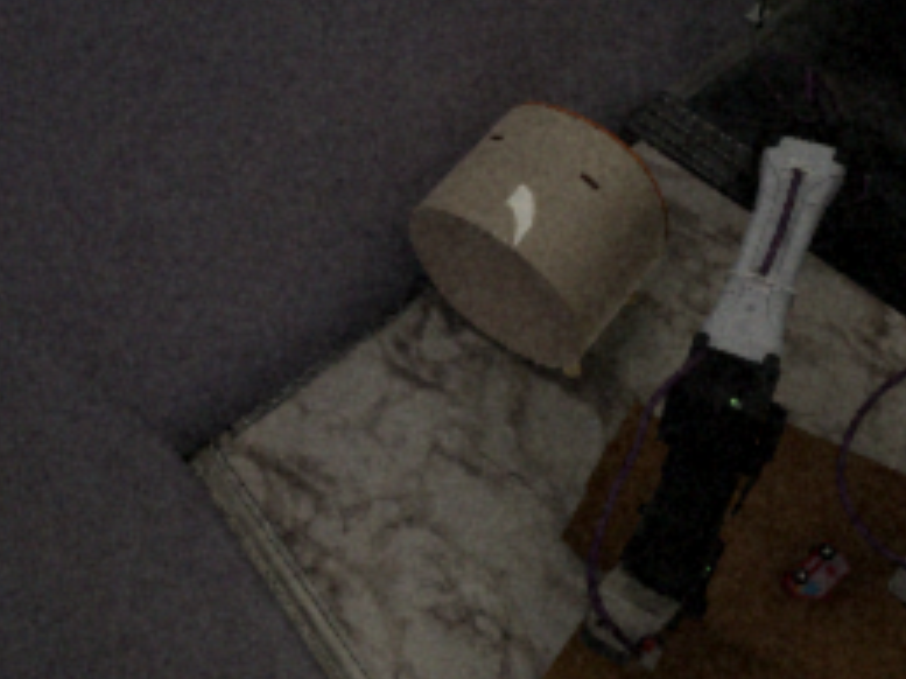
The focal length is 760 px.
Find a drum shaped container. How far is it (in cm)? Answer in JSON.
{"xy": [543, 267], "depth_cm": 71.1}
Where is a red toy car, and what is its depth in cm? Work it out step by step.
Location: (830, 565)
Edge pixels: (792, 598), (843, 553)
Apparent size = √((843 − 792)² + (598 − 553)²) = 68 px
Actual size ≈ 6.8 cm
Depth = focal length × actual size / apparent size = 760 × 6.8 / 68 = 76.0 cm
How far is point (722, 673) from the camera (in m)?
0.672
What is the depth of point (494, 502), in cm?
82.4
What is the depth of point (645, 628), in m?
0.570
